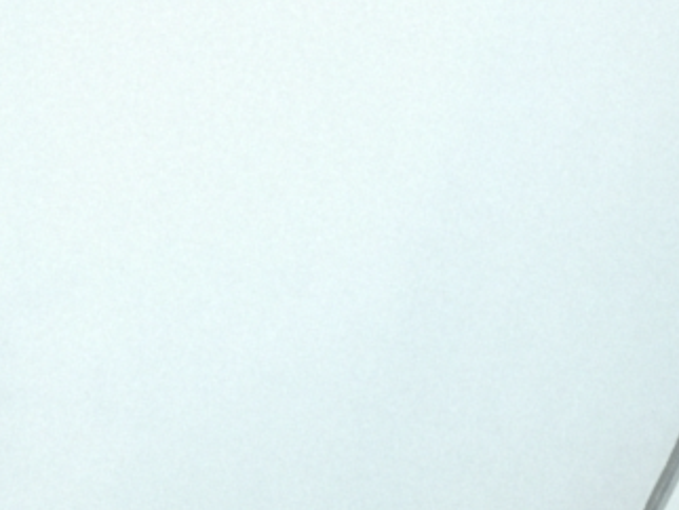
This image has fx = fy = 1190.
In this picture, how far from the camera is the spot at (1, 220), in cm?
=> 81.2 cm
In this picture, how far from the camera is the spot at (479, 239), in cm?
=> 86.0 cm
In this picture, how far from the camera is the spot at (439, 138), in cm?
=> 80.6 cm
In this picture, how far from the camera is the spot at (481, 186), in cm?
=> 83.3 cm
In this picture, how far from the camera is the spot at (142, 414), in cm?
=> 93.0 cm
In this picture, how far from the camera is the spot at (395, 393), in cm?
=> 94.2 cm
